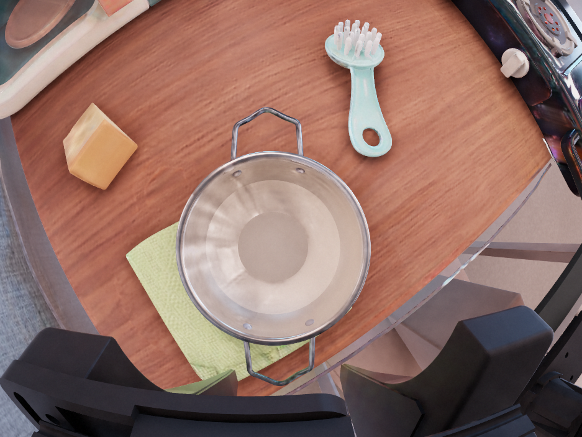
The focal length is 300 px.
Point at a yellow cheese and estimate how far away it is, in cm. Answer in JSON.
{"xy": [107, 147], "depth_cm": 15.3}
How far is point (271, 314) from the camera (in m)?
0.162
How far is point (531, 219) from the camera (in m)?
1.015
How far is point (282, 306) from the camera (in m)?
0.167
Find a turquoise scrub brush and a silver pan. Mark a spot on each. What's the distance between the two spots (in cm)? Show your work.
Turquoise scrub brush: pixel (363, 53), depth ~ 17.7 cm
Silver pan: pixel (247, 226), depth ~ 17.3 cm
Gap in the image plane ~ 13.2 cm
Depth gap = 17.7 - 17.3 = 0.4 cm
Total distance = sqrt(gap in the image plane**2 + depth gap**2) = sqrt(13.2**2 + 0.4**2) = 13.2 cm
